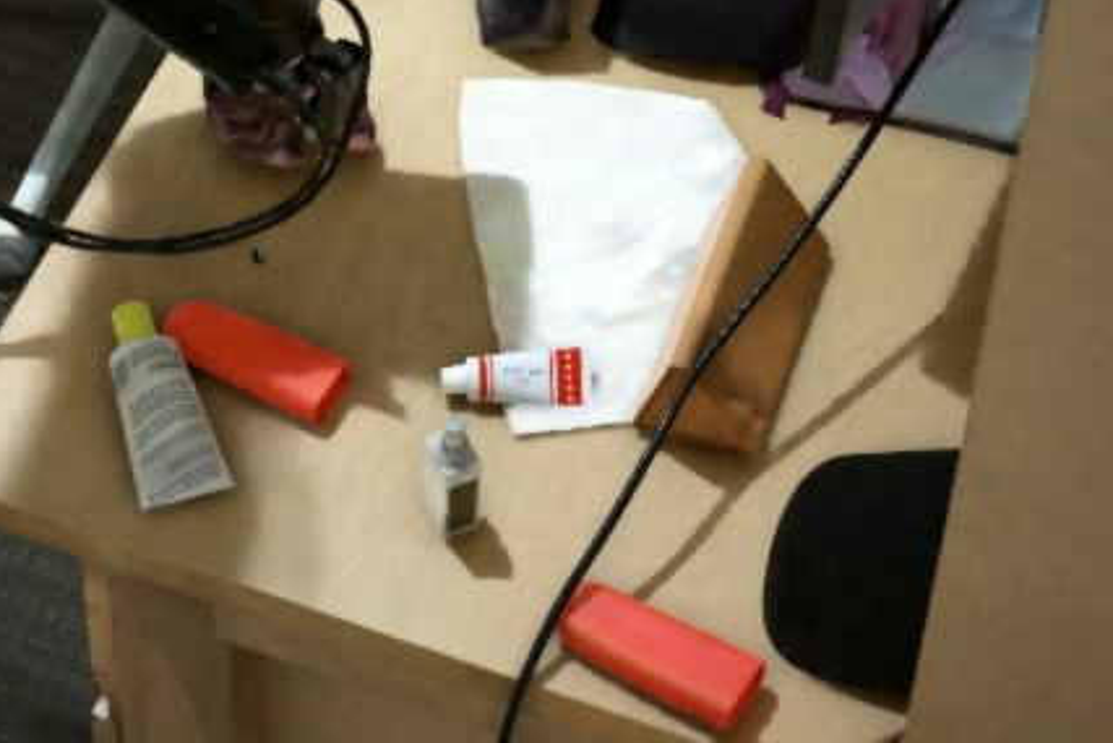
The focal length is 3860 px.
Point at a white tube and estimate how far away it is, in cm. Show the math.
Location: (147, 371)
Edge pixels: (147, 336), (187, 497)
Size in pixels = √((187 - 147)² + (497 - 336)²) = 166 px
Real size ≈ 9.7 cm
Distance = focal length · real size / size in pixels = 3860 · 9.7 / 166 = 225.6 cm
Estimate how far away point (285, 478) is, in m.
2.13
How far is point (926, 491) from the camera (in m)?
2.11
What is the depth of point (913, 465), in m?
2.12
